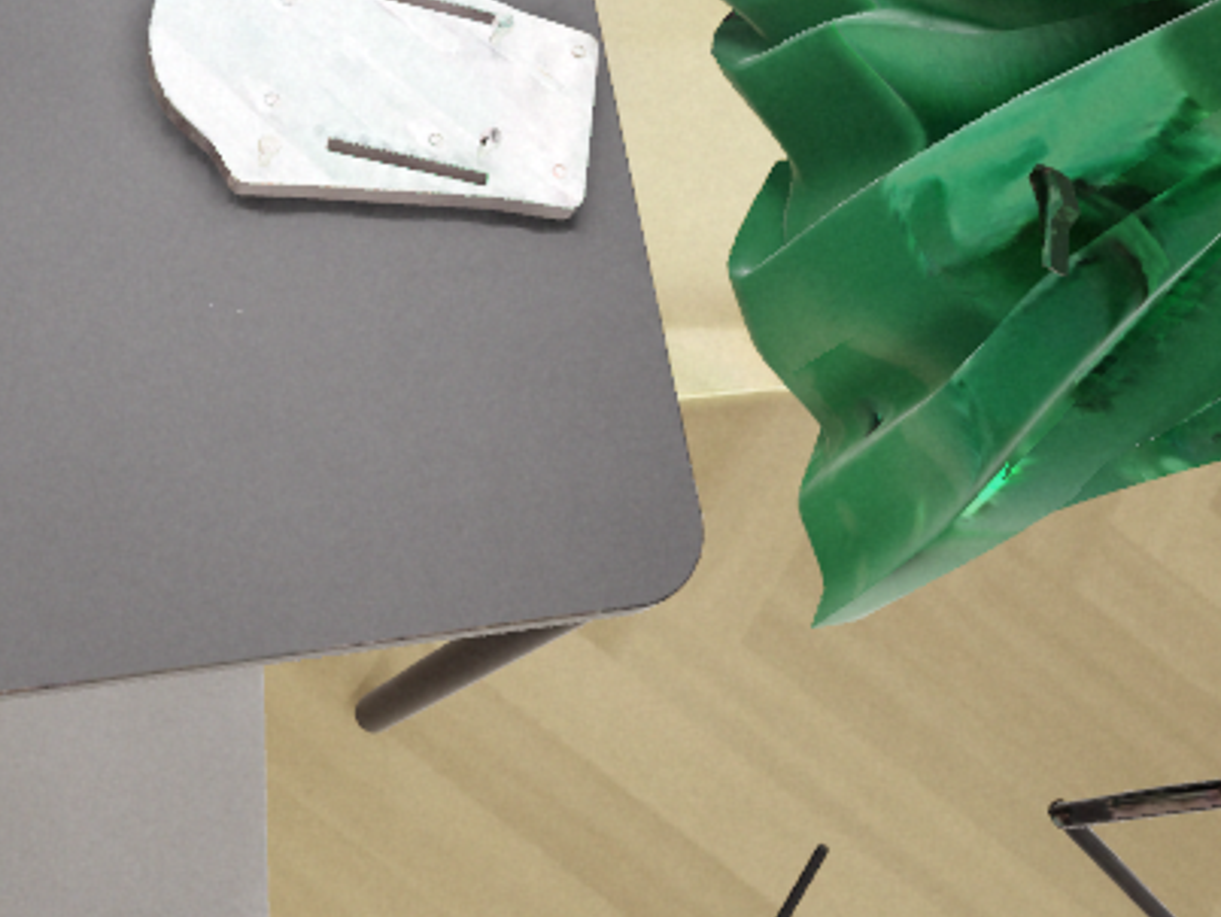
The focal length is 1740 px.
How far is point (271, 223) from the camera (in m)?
1.032
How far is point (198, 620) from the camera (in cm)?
94.1
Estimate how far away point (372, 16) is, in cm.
107.6
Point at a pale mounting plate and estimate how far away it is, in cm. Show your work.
Pixel: (268, 95)
Opposite edges: (146, 39), (595, 73)
Apparent span = √((595 − 146)² + (73 − 39)²) = 450 px
Actual span ≈ 28.0 cm
Distance = focal length × actual span ÷ apparent span = 1740 × 28.0 ÷ 450 = 108.3 cm
